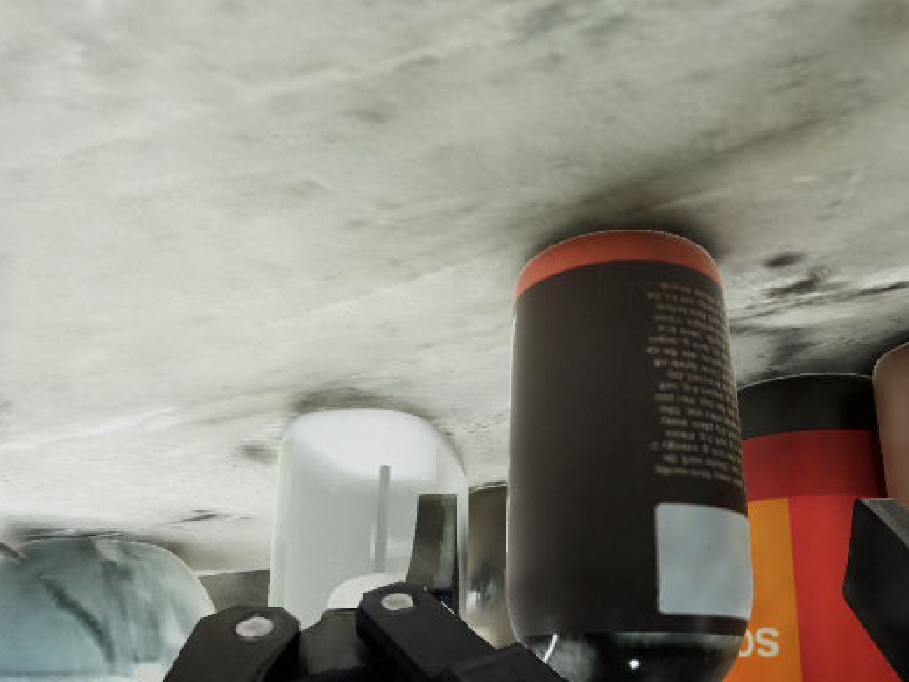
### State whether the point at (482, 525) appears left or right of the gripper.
left

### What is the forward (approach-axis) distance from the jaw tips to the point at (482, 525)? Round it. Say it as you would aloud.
twenty-three centimetres

